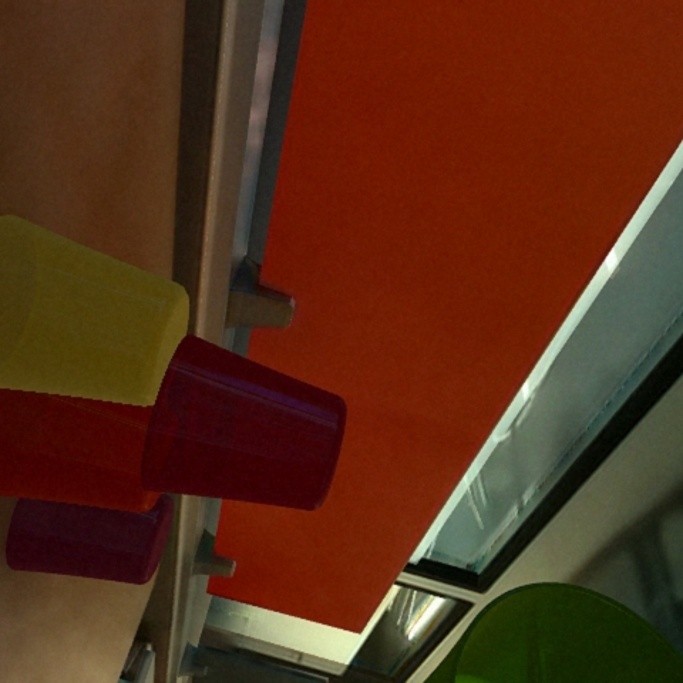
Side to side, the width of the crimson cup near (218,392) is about 81 millimeters.
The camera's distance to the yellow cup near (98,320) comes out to 237 millimeters.
